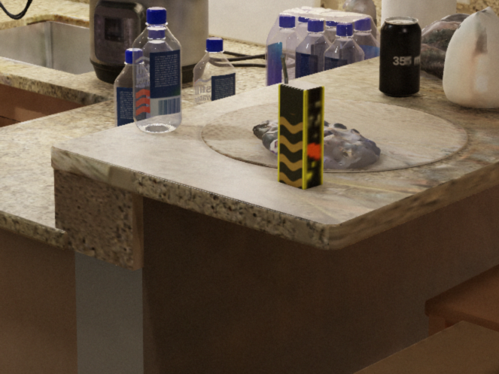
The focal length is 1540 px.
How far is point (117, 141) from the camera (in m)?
2.21
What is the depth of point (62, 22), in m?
3.71
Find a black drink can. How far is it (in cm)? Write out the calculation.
Position in the image: (398, 36)
Edge pixels: (398, 97), (401, 16)
Apparent size = sqrt((401 - 398)^2 + (97 - 16)^2) = 81 px
Real size ≈ 13.4 cm
Distance from the camera = focal length * real size / apparent size = 1540 * 13.4 / 81 = 254.8 cm
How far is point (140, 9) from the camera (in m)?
2.94
